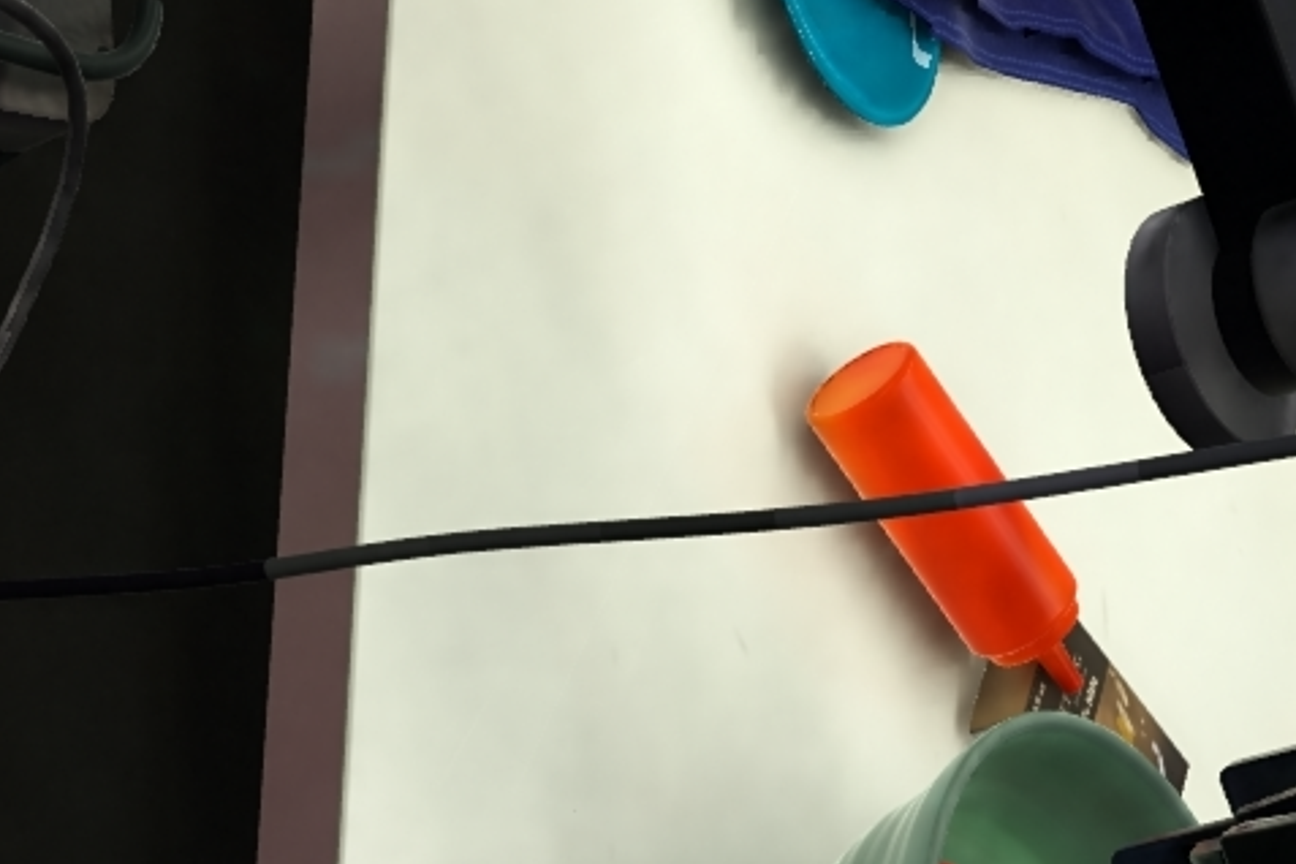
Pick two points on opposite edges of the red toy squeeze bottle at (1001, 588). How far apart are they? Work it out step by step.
Actual size ≈ 3.6 cm
Edge pixels: (951, 624), (1056, 549)
Size in pixels = √((1056 - 951)² + (624 - 549)²) = 129 px
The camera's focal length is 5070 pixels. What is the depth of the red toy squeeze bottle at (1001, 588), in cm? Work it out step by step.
Distance from the camera = focal length × actual size / size in pixels = 5070 × 3.6 / 129 = 141.5 cm
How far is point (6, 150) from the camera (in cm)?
125.6
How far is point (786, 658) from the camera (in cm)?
136.0
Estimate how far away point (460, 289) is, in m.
1.280
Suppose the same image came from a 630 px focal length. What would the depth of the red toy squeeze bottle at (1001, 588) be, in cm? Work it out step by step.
Distance from the camera = focal length × actual size / size in pixels = 630 × 3.6 / 129 = 17.6 cm
